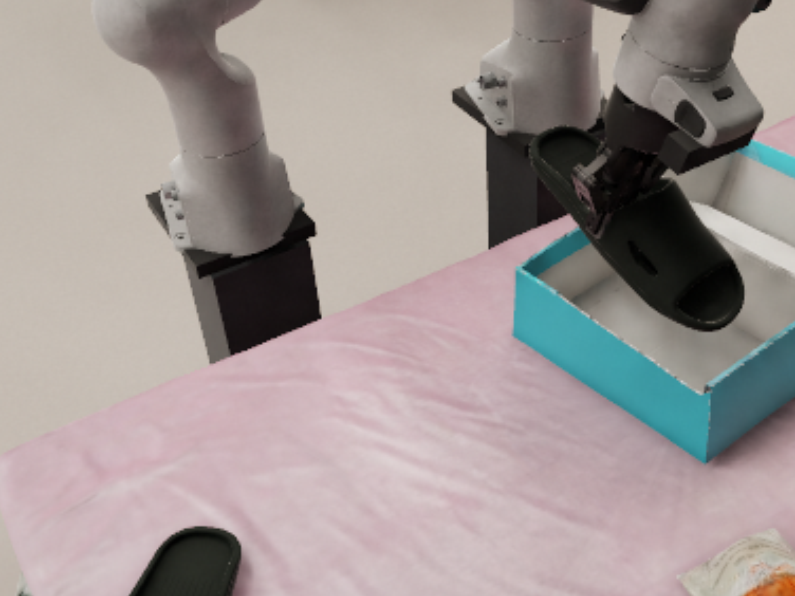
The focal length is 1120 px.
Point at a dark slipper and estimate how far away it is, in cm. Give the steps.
Location: (709, 294)
Edge pixels: (600, 255), (682, 191)
Apparent size = sqrt((682 - 600)**2 + (255 - 191)**2) = 104 px
Real size ~ 9.8 cm
Distance from the camera = focal length * real size / apparent size = 1120 * 9.8 / 104 = 105.5 cm
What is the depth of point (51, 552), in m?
1.12
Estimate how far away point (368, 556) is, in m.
1.08
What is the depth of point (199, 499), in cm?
115.5
